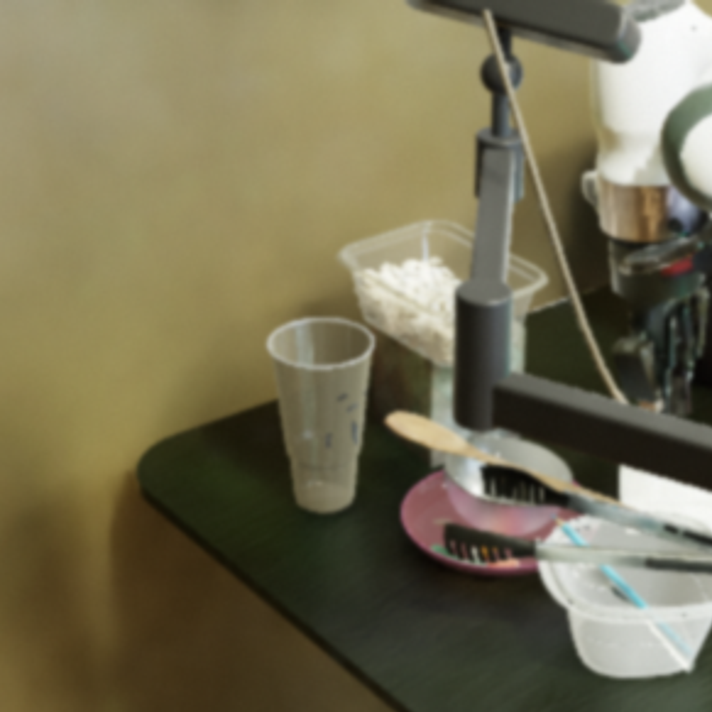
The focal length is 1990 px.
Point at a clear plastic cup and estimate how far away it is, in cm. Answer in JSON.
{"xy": [331, 429], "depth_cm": 185.9}
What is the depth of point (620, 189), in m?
1.56
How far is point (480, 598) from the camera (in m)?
1.81
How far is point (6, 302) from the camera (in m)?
1.86
